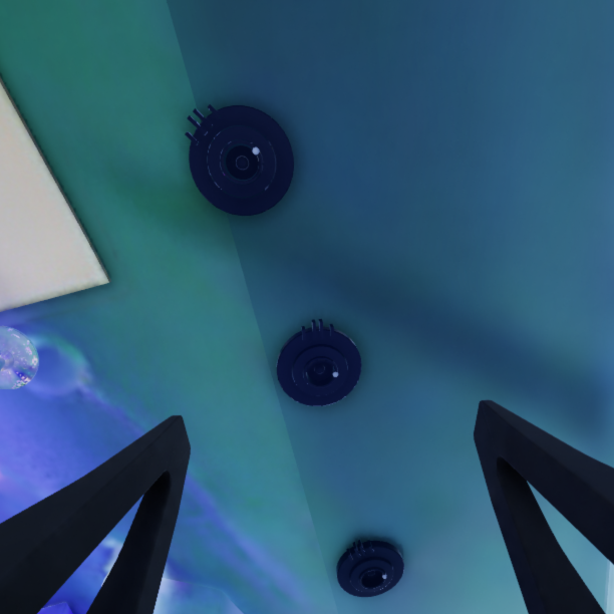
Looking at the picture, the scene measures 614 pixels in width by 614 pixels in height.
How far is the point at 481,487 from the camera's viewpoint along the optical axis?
301 millimetres

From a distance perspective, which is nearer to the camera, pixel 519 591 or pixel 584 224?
pixel 584 224

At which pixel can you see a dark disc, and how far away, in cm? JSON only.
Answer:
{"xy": [255, 151], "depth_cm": 20.3}

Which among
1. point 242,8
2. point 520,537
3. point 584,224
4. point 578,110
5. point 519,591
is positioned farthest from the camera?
point 519,591

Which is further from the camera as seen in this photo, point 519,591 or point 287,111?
point 519,591

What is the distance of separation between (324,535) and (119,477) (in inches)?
10.56

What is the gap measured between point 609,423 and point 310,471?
0.230 meters

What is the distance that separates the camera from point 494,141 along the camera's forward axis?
223 mm

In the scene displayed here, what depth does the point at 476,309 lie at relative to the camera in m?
0.254

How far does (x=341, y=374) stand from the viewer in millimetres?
249

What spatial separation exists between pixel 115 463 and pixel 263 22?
0.680ft

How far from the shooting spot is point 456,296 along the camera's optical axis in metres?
0.250

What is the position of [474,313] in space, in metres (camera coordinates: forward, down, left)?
(0.255, 0.004, -0.110)

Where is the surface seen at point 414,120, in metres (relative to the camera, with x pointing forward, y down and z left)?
(0.216, -0.102, -0.060)

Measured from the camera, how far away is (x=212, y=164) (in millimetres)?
206

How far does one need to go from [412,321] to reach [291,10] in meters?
0.182

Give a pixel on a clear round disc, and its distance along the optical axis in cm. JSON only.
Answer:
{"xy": [11, 347], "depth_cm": 22.2}

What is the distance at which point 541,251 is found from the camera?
0.805 ft

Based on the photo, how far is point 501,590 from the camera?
34.0 cm
